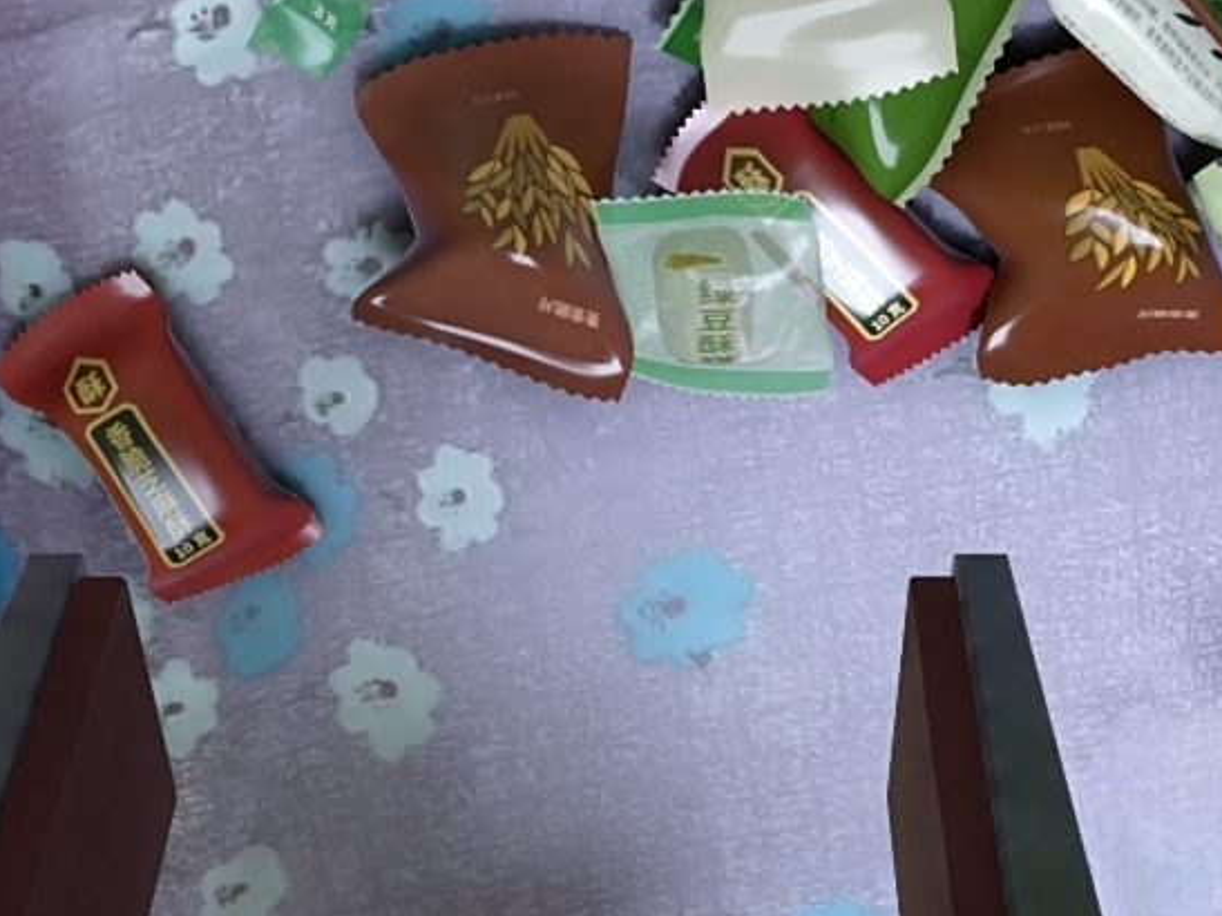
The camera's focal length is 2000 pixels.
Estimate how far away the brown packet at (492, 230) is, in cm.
37.6
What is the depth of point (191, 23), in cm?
37.8
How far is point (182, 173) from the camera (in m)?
0.387
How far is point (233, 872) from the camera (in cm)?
42.6
